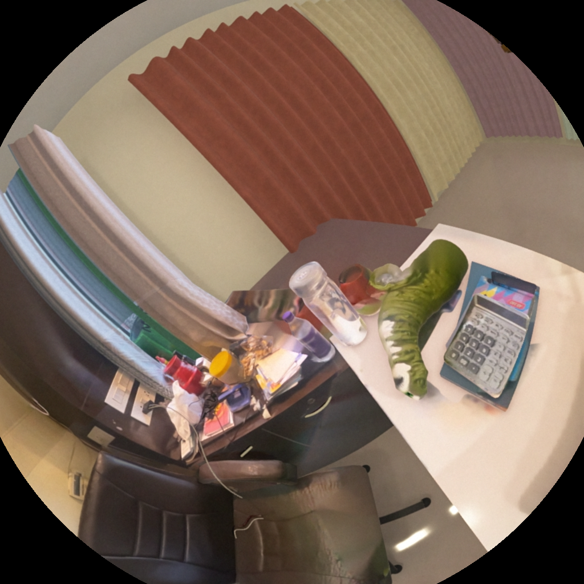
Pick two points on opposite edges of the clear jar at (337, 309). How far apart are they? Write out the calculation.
Physical span ≈ 8.0 cm
Opposite edges: (322, 322), (348, 301)
Span in pixels = √((348 − 322)² + (322 − 301)²) = 33 px
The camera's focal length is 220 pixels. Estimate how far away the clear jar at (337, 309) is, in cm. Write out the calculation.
Depth = focal length × physical span / span in pixels = 220 × 8.0 / 33 = 53.3 cm
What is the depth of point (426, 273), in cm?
42.1
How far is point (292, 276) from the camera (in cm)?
51.5
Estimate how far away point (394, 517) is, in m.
0.497
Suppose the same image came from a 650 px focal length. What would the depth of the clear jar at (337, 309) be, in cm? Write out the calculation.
Depth = focal length × physical span / span in pixels = 650 × 8.0 / 33 = 157.6 cm
